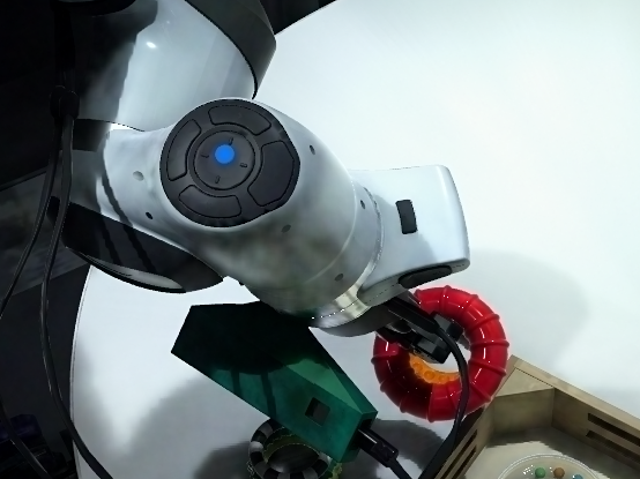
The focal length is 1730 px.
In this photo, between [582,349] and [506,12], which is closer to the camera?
[582,349]

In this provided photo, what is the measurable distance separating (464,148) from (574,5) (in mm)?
201

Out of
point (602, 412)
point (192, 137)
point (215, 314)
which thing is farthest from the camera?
point (602, 412)

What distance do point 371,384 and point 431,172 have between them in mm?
332

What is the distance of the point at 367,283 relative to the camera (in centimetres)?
99.2

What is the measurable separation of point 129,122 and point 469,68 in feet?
2.044

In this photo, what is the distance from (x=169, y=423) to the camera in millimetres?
1298

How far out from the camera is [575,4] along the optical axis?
5.119 feet

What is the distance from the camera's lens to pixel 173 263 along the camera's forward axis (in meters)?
0.937

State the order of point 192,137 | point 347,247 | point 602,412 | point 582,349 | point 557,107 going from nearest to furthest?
point 192,137 → point 347,247 → point 602,412 → point 582,349 → point 557,107

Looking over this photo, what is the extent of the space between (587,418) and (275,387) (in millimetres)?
306

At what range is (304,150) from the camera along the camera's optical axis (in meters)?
0.893

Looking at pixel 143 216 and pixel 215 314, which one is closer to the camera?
pixel 143 216

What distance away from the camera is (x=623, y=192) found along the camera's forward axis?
141.8 cm

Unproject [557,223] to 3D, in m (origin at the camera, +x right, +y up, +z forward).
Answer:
(0.192, 0.013, 1.400)

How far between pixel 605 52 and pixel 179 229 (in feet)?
2.355

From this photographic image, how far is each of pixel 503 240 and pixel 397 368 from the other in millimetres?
244

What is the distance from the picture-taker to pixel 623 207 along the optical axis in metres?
1.407

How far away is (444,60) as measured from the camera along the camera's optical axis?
4.999 ft

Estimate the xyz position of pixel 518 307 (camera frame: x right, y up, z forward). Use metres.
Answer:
(0.154, -0.053, 1.349)

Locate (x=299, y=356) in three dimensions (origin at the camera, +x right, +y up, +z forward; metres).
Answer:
(-0.012, -0.069, 1.026)

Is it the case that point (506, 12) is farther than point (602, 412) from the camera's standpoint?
Yes

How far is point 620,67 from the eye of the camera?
4.945 feet
